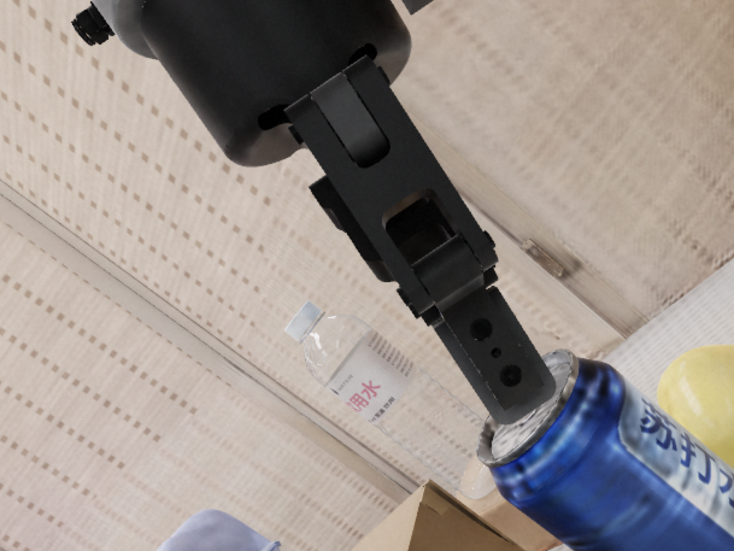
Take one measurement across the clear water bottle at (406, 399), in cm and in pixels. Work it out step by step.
Physical span ≈ 5.8 cm
Opposite edges: (382, 431), (428, 373)
Apparent span = √((428 - 382)² + (431 - 373)²) = 74 px
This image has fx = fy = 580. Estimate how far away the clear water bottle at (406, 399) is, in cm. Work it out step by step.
Depth = focal length · physical span / apparent span = 580 · 5.8 / 74 = 45.5 cm
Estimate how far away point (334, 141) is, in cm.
13.8
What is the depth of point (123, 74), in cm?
56.4
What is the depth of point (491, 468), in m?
0.218
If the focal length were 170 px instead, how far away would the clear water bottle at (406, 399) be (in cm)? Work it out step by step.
Depth = focal length · physical span / apparent span = 170 · 5.8 / 74 = 13.3 cm
